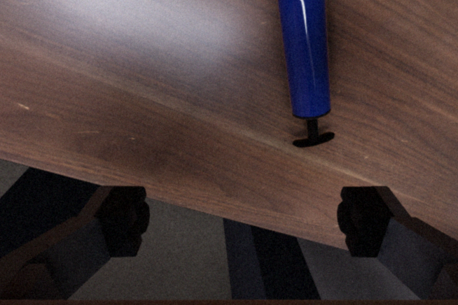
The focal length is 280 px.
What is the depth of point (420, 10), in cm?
25.0
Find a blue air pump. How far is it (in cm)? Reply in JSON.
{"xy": [305, 86], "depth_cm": 23.2}
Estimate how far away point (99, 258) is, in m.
0.086
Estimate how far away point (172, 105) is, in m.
0.259
